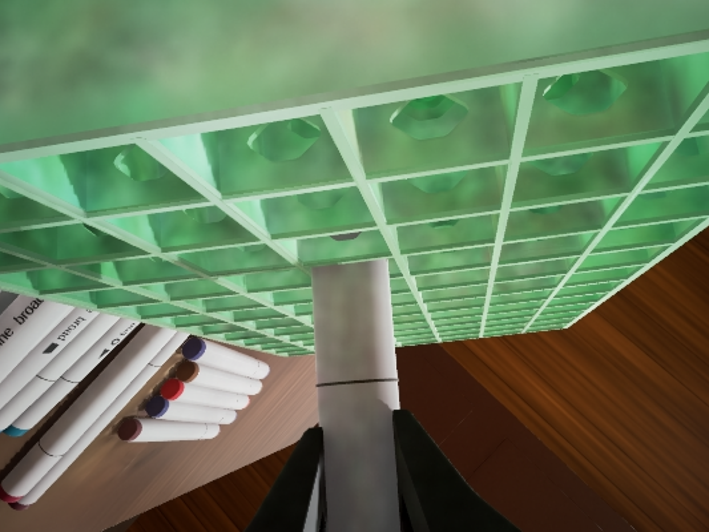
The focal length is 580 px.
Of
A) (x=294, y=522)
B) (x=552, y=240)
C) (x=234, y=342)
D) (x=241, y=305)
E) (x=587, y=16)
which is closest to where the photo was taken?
(x=587, y=16)

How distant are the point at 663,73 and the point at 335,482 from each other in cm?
8.3

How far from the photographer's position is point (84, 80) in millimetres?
60

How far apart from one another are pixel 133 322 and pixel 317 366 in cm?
19.6

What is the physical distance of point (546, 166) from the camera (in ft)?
0.36

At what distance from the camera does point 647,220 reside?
102mm

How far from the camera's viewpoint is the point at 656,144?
7.3 centimetres

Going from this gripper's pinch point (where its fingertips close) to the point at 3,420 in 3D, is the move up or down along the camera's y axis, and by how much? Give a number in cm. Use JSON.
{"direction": "down", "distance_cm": 3.4}

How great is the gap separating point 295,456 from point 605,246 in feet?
0.25

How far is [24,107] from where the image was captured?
0.06 m

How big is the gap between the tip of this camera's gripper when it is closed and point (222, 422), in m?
0.42

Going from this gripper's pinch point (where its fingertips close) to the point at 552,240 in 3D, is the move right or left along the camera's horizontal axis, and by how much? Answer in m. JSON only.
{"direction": "right", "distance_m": 0.042}

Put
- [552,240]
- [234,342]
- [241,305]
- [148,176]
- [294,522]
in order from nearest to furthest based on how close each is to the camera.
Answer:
1. [294,522]
2. [148,176]
3. [552,240]
4. [241,305]
5. [234,342]

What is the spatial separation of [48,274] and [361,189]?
0.267 feet

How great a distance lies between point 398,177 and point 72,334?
0.731ft

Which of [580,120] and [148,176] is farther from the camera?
[148,176]

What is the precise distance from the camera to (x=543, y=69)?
0.167 ft

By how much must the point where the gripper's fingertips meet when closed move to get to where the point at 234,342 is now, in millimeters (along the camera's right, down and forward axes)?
(-46, -5, 110)

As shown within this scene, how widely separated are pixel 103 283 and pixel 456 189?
0.08 meters

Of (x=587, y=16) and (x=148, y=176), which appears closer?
(x=587, y=16)

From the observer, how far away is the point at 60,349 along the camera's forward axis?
0.25 metres

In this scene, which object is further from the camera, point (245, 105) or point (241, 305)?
point (241, 305)

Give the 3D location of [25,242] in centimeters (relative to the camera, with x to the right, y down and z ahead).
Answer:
(-5.3, -0.4, 9.5)

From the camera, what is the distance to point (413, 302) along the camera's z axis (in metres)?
0.17

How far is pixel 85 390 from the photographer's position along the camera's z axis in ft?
1.05

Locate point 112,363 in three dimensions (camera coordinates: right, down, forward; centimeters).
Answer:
(-13.0, 5.3, 31.7)

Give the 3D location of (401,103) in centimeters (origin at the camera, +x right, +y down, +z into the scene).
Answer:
(0.6, -2.1, 7.4)
